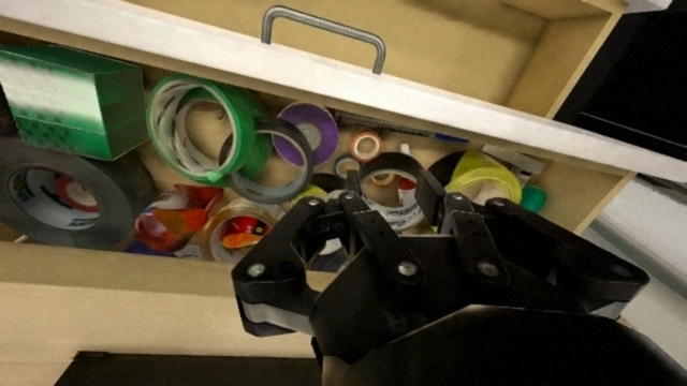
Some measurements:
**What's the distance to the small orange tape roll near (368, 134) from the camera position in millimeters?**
280

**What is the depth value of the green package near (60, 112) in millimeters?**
199

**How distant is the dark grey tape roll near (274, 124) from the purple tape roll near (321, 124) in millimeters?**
52

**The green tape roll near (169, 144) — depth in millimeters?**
231

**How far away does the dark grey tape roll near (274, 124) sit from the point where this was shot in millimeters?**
232

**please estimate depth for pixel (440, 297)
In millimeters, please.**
73

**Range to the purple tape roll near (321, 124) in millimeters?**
262

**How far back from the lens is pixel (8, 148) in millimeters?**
221

